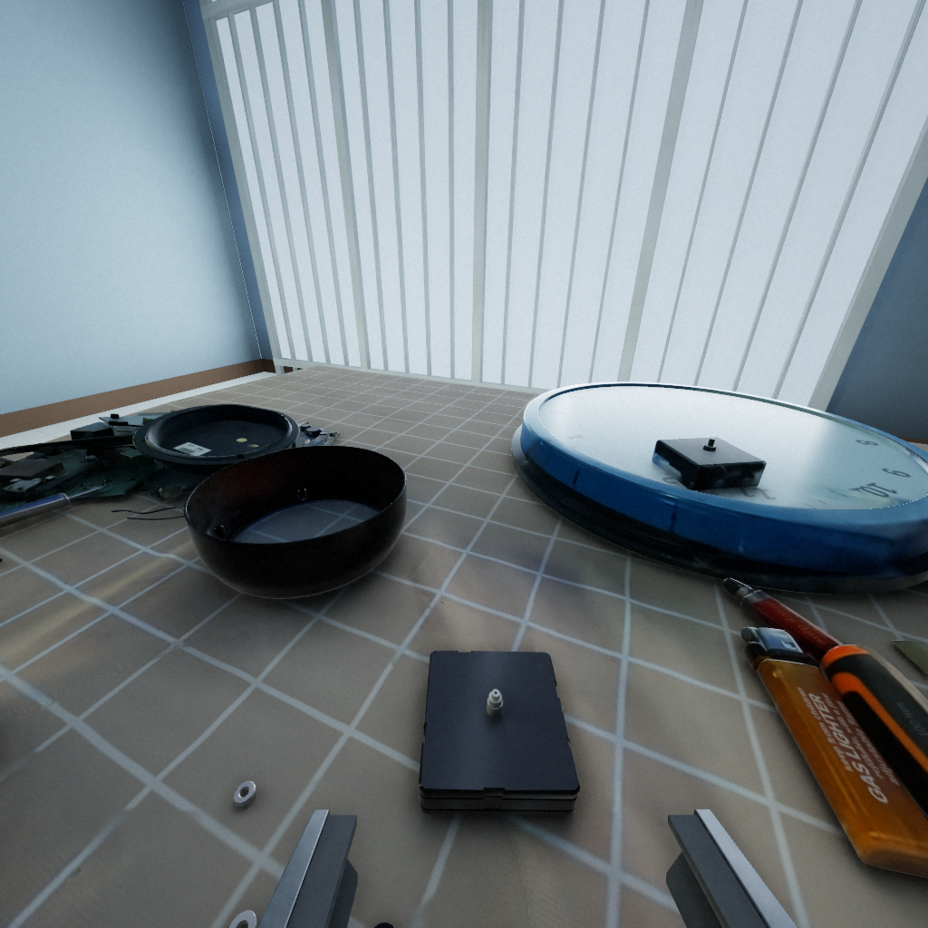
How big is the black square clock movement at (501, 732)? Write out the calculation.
True span ≈ 5.5 cm
Edges: (424, 732), (567, 732)
Span in pixels = 567 - 424 = 143 px
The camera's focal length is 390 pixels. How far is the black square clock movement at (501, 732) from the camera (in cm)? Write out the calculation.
Depth = focal length · true span / span in pixels = 390 · 5.5 / 143 = 15.0 cm
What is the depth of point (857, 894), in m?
0.123
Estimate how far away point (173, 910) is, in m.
0.117
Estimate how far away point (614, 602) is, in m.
0.232
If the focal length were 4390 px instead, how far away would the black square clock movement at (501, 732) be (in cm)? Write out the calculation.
Depth = focal length · true span / span in pixels = 4390 · 5.5 / 143 = 168.8 cm
